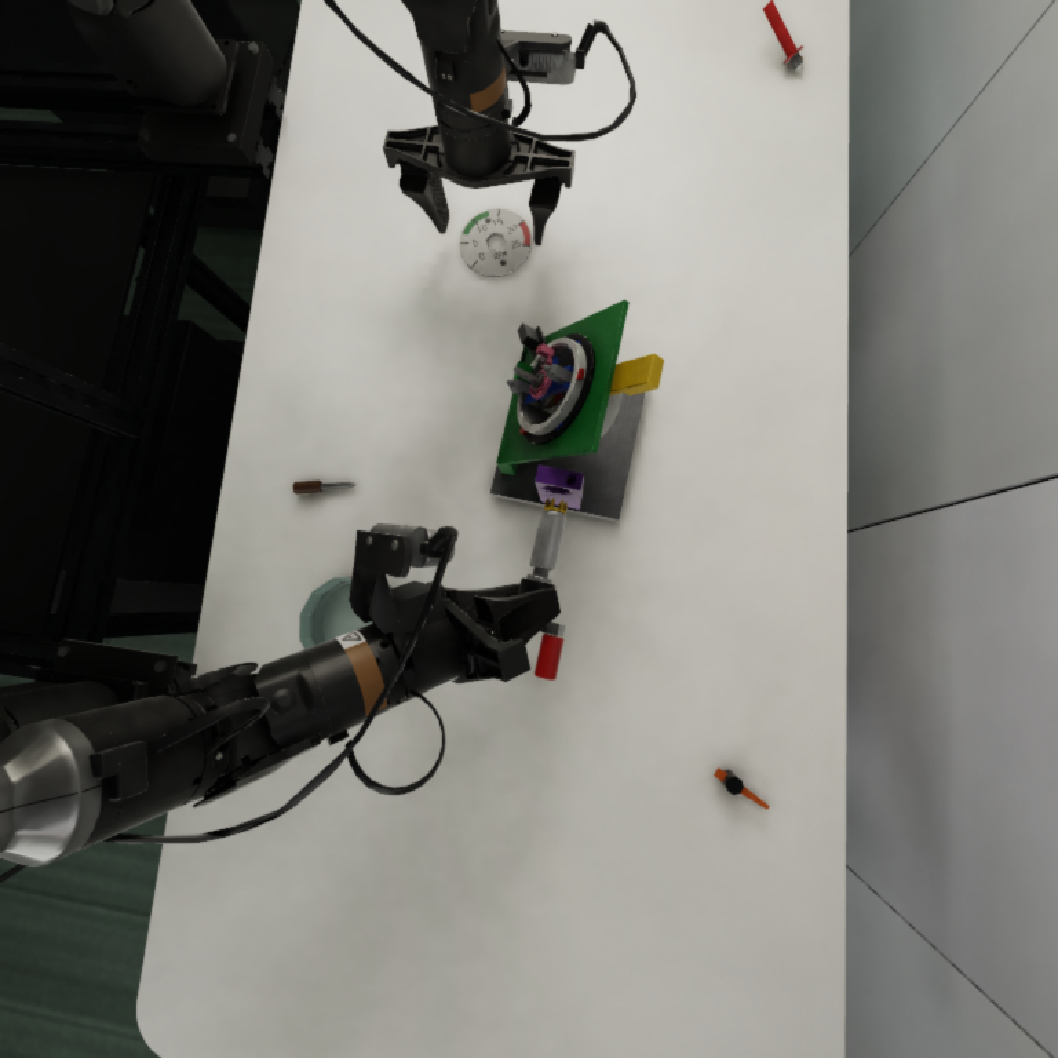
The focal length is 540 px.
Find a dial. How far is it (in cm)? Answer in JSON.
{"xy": [515, 255], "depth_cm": 56.1}
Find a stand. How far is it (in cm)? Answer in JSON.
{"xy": [526, 469], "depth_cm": 51.8}
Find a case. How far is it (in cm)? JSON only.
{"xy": [537, 416], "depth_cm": 46.6}
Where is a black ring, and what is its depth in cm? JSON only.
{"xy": [583, 398], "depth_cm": 40.1}
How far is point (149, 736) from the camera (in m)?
0.25
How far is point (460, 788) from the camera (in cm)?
49.4
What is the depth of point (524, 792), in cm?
48.9
